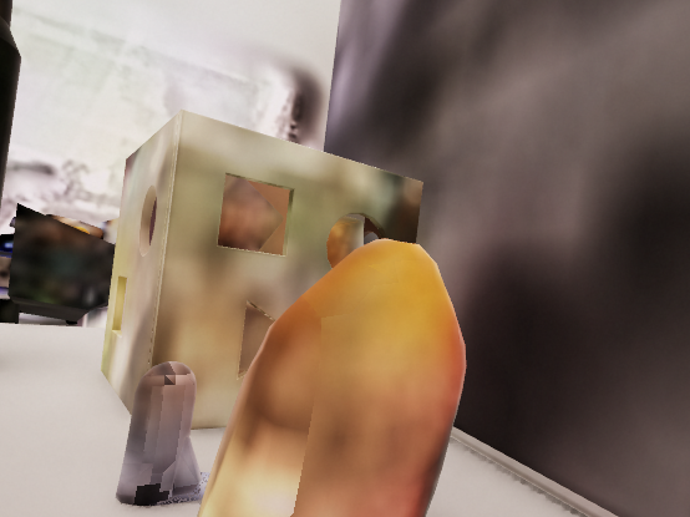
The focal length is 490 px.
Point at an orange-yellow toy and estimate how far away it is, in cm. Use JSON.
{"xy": [356, 481], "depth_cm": 10.1}
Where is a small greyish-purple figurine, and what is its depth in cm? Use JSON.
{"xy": [148, 470], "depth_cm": 14.7}
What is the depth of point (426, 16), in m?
0.34
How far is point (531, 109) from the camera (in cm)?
22.4
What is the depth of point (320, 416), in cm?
10.1
